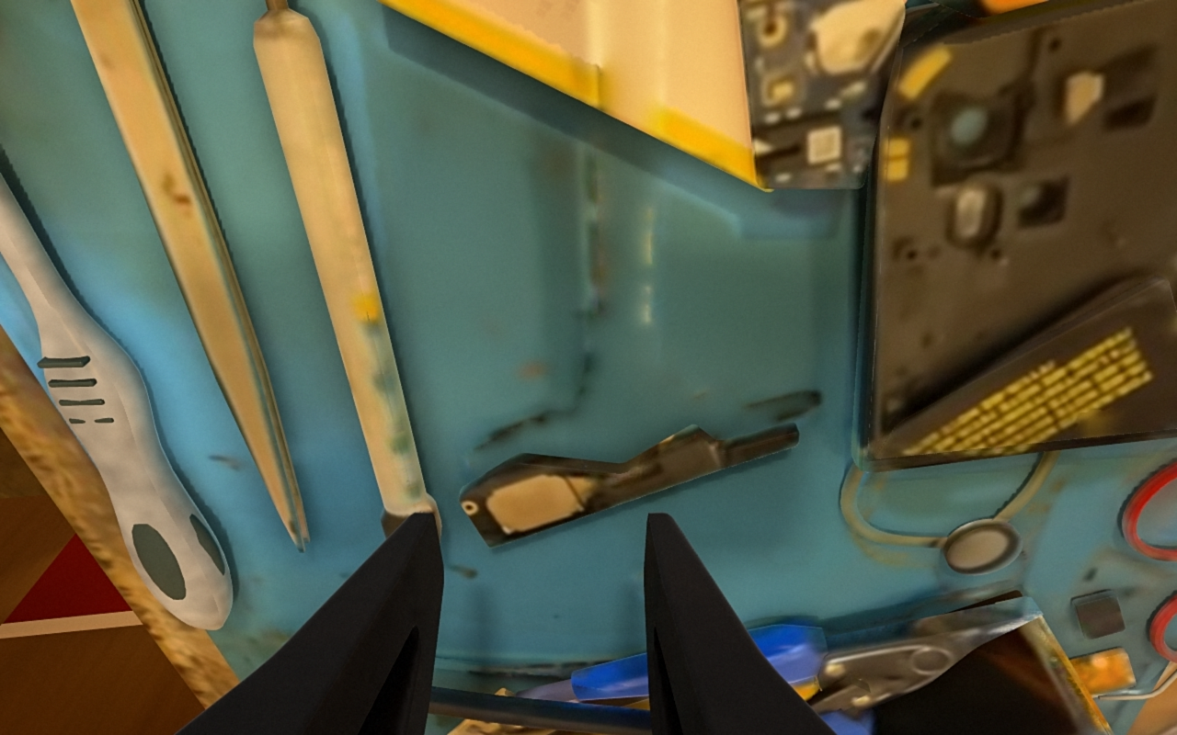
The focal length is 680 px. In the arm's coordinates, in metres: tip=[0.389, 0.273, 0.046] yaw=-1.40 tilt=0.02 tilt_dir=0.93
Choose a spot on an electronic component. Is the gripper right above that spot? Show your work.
Electronic component: at (506, 503)
Going straight down, the gripper lands at: (555, 399)
Offset right in the picture ≈ -0.011 m
Offset up in the picture ≈ -0.022 m
Picture right, in the arm's axes = (cos(yaw), sin(yaw)) = (cos(-1.40), sin(-1.40)) = (0.170, -0.985)
Picture up, in the arm's axes = (-sin(yaw), cos(yaw)) = (0.985, 0.170)
Move = offset right * picture right + offset up * picture up = -0.011 * (0.170, -0.985) + (-0.022) * (0.985, 0.170) = (-0.024, 0.007) m
New position = tip + move = (0.389, 0.273) + (-0.024, 0.007) = (0.365, 0.280) m
Distance to move = sqrt((-0.024)^2 + 0.007^2) = 0.025 m
Lined up (within 0.02 m)? 0.025 >= 0.02, so no
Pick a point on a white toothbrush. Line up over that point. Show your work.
White toothbrush: at (108, 411)
Going straight down, the gripper lands at: (555, 399)
Offset right in the picture ≈ -0.080 m
Offset up in the picture ≈ 0.003 m
Picture right, in the arm's axes = (cos(yaw), sin(yaw)) = (cos(-1.40), sin(-1.40)) = (0.170, -0.985)
Picture up, in the arm's axes = (-sin(yaw), cos(yaw)) = (0.985, 0.170)
Move = offset right * picture right + offset up * picture up = -0.080 * (0.170, -0.985) + 0.003 * (0.985, 0.170) = (-0.011, 0.079) m
New position = tip + move = (0.389, 0.273) + (-0.011, 0.079) = (0.378, 0.352) m
Distance to move = sqrt((-0.011)^2 + 0.079^2) = 0.080 m
Lined up before the move (within 0.02 m)? 0.080 >= 0.02, so no
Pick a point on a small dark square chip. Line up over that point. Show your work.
Small dark square chip: at (1103, 606)
Going straight down, the gripper lands at: (555, 399)
Offset right in the picture ≈ 0.124 m
Offset up in the picture ≈ -0.055 m
Picture right, in the arm's axes = (cos(yaw), sin(yaw)) = (cos(-1.40), sin(-1.40)) = (0.170, -0.985)
Picture up, in the arm's axes = (-sin(yaw), cos(yaw)) = (0.985, 0.170)
Move = offset right * picture right + offset up * picture up = 0.124 * (0.170, -0.985) + (-0.055) * (0.985, 0.170) = (-0.033, -0.131) m
New position = tip + move = (0.389, 0.273) + (-0.033, -0.131) = (0.356, 0.142) m
Distance to move = sqrt((-0.033)^2 + (-0.131)^2) = 0.135 m
Lined up before the move (within 0.02 m)? 0.135 >= 0.02, so no
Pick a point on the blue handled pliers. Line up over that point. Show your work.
Blue handled pliers: at (844, 684)
Going straight down, the gripper lands at: (555, 399)
Offset right in the picture ≈ 0.065 m
Offset up in the picture ≈ -0.070 m
Picture right, in the arm's axes = (cos(yaw), sin(yaw)) = (cos(-1.40), sin(-1.40)) = (0.170, -0.985)
Picture up, in the arm's axes = (-sin(yaw), cos(yaw)) = (0.985, 0.170)
Move = offset right * picture right + offset up * picture up = 0.065 * (0.170, -0.985) + (-0.070) * (0.985, 0.170) = (-0.058, -0.076) m
New position = tip + move = (0.389, 0.273) + (-0.058, -0.076) = (0.331, 0.197) m
Distance to move = sqrt((-0.058)^2 + (-0.076)^2) = 0.096 m
Lined up before the move (within 0.02 m)? 0.096 >= 0.02, so no
